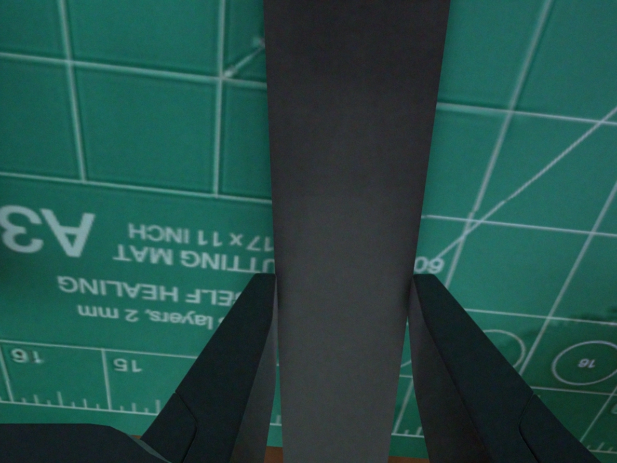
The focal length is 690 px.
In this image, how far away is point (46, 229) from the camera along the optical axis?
0.141 metres

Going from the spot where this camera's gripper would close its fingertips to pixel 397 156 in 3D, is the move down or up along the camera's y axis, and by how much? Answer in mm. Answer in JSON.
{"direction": "up", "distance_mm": 24}

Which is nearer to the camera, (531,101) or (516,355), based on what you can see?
(531,101)

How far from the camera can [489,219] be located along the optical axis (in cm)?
13.7

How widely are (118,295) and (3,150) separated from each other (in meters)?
0.042

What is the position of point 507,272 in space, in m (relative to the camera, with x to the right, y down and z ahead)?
(0.043, 0.009, 0.147)

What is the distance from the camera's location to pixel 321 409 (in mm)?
153

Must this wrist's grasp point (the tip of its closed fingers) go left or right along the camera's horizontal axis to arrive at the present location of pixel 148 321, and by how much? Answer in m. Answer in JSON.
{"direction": "left", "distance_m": 0.042}

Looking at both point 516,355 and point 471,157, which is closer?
point 471,157

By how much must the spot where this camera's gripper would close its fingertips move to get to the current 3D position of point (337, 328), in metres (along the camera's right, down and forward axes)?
(0.001, 0.007, 0.005)

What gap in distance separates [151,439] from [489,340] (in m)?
0.053

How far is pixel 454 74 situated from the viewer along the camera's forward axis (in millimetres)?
117

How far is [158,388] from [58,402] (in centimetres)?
2.8

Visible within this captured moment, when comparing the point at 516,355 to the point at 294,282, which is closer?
the point at 294,282

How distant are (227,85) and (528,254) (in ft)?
0.234

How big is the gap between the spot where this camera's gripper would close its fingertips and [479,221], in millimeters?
33

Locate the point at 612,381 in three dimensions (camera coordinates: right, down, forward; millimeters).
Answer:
(76, 37, 170)

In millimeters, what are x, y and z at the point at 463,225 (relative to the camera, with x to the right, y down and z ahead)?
(31, -1, 138)

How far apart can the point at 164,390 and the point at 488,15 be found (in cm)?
12.0

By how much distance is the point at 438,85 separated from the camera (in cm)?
10.1

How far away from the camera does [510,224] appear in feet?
0.452

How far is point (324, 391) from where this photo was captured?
149 mm

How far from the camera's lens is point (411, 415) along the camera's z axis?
0.595 ft

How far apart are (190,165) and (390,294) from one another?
0.045 metres

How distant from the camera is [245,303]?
11.7cm

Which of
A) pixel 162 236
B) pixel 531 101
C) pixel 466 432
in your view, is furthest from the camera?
pixel 162 236

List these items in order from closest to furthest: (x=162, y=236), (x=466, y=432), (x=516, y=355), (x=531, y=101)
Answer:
(x=466, y=432)
(x=531, y=101)
(x=162, y=236)
(x=516, y=355)
